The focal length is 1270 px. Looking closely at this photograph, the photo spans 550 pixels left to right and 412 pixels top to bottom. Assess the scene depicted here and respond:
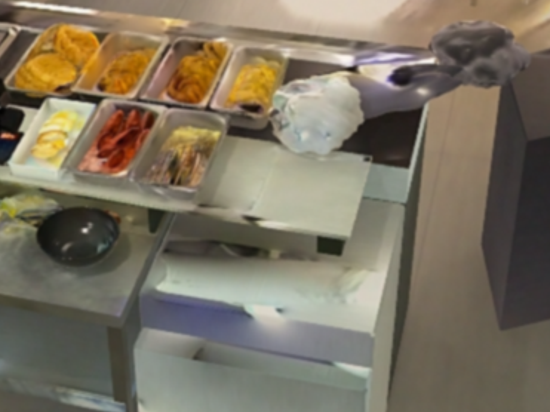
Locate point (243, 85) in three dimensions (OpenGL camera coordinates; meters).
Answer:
(-0.082, 0.319, -3.359)

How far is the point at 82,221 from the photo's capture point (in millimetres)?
3069

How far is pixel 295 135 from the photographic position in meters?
3.111

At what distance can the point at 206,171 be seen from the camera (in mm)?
3028

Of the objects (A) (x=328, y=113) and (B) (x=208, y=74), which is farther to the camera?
(B) (x=208, y=74)

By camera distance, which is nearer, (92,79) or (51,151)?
(51,151)

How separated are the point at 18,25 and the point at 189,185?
0.959 m

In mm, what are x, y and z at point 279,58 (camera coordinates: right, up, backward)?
(12, 402, -3468)

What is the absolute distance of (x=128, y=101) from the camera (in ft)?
10.694

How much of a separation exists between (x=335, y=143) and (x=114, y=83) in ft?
2.070

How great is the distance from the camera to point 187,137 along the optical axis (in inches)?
125.63

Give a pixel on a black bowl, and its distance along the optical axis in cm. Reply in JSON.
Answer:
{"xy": [95, 236], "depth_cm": 305.8}

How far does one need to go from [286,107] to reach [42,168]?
61.7cm

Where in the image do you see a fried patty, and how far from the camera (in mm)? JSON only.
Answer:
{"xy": [37, 71], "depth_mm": 3355}

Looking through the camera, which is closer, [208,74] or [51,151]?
[51,151]

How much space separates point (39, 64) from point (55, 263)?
675 millimetres

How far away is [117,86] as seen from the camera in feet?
10.987

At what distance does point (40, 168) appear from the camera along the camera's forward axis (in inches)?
120.39

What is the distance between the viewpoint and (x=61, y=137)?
3.185 metres
